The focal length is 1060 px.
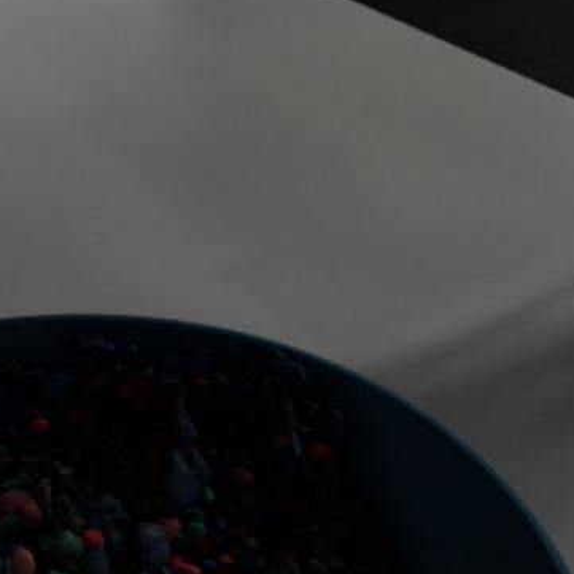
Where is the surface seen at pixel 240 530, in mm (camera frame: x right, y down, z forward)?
(-10, 51, 222)

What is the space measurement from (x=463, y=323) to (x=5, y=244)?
174mm

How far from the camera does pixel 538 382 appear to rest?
1.107 feet

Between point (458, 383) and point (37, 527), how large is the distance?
0.541ft

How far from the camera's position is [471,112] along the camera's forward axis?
1.691ft

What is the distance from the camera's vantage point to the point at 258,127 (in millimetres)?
495

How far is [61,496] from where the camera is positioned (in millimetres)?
210

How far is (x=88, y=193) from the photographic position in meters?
0.438

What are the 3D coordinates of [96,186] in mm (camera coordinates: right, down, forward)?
(-80, -42, 443)

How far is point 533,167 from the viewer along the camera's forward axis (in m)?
0.466

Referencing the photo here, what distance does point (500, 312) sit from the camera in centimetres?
37.0

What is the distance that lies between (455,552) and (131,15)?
1.580 feet

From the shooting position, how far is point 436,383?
336 mm

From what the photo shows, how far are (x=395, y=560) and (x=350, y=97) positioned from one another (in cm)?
34.1

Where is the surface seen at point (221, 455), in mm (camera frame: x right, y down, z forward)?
(-14, 37, 229)

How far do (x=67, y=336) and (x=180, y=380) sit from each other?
0.028 m

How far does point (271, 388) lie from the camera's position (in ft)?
0.758
